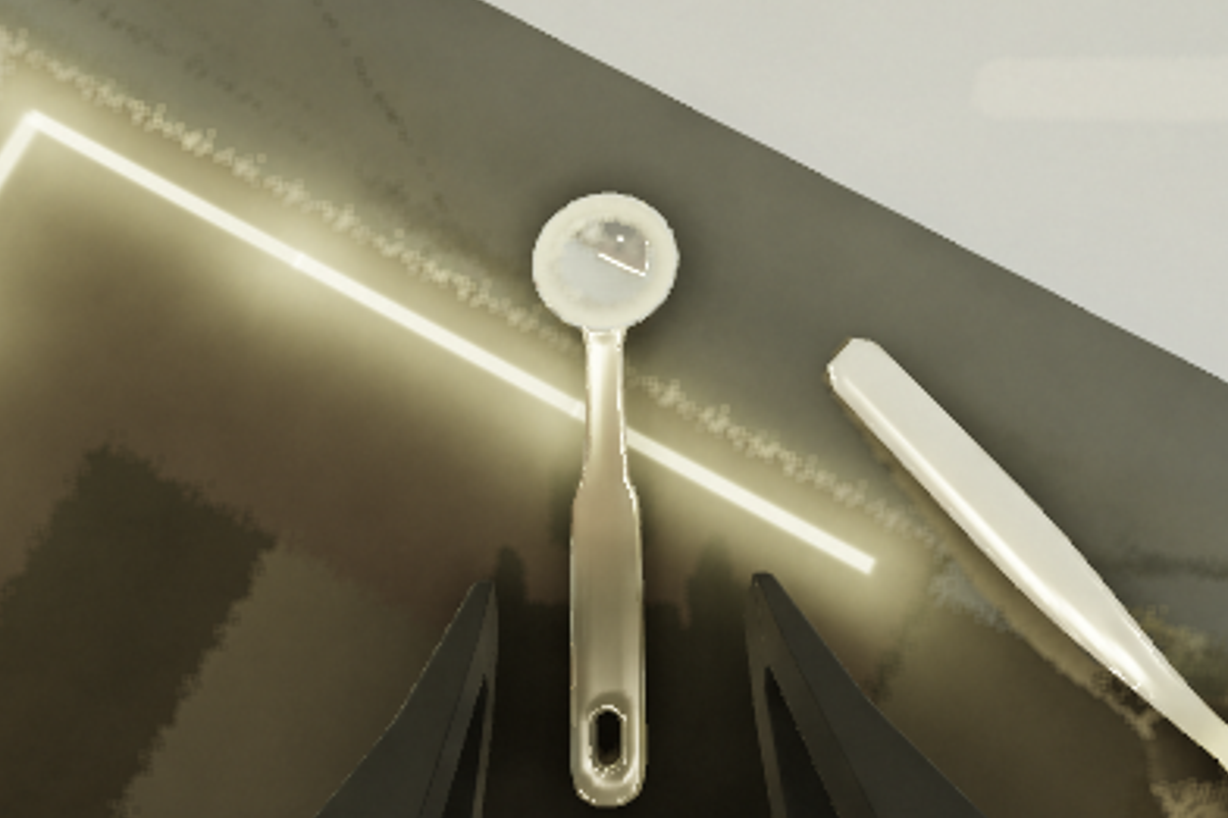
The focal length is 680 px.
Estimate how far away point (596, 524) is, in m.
0.133
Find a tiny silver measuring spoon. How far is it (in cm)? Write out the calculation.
Location: (606, 293)
Edges: (604, 195), (604, 804)
Size in pixels = 804 - 195 = 609 px
Physical size ≈ 12.2 cm
Depth = focal length × physical size / size in pixels = 680 × 12.2 / 609 = 13.6 cm
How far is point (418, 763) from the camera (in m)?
0.083
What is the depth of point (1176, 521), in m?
0.141
